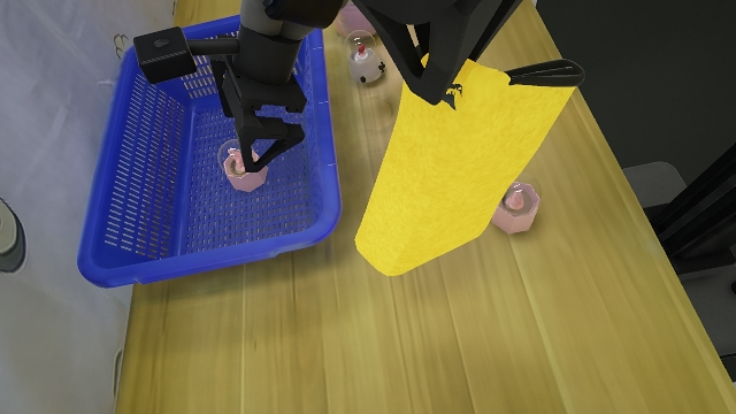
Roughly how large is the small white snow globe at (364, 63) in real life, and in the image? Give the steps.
Real size: about 7.0 cm
Opposite edges: (352, 32), (372, 81)
Apparent size = sqrt((372 - 352)^2 + (81 - 32)^2) = 53 px
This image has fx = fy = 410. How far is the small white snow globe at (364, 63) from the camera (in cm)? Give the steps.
Depth = focal length * real size / apparent size = 410 * 7.0 / 53 = 54.2 cm
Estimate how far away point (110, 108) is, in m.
0.479
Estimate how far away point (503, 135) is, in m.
0.187
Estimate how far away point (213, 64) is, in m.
0.430
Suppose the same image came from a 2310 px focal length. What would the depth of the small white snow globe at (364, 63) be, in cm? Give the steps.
Depth = focal length * real size / apparent size = 2310 * 7.0 / 53 = 305.1 cm
